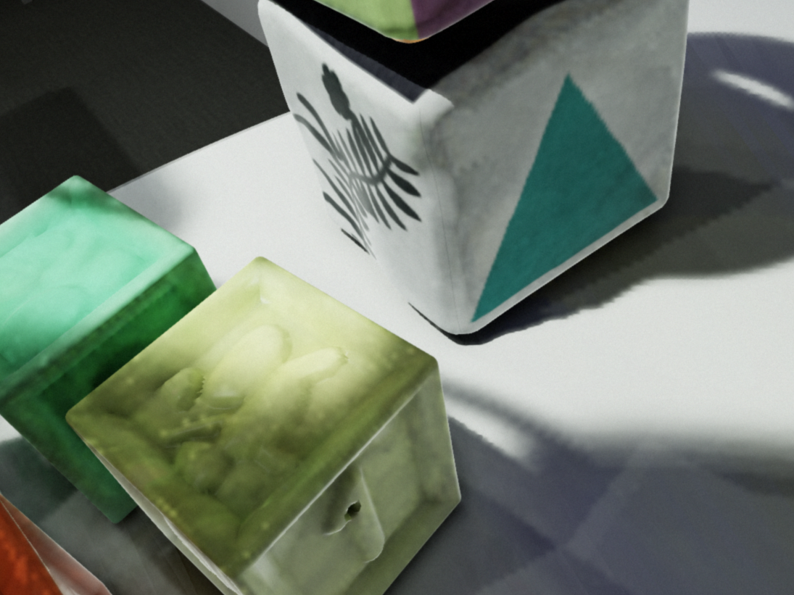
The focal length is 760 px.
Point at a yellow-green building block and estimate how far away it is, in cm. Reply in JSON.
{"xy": [310, 412], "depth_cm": 14.2}
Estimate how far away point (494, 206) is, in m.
0.179
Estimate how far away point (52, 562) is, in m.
0.159
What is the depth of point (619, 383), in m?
0.192
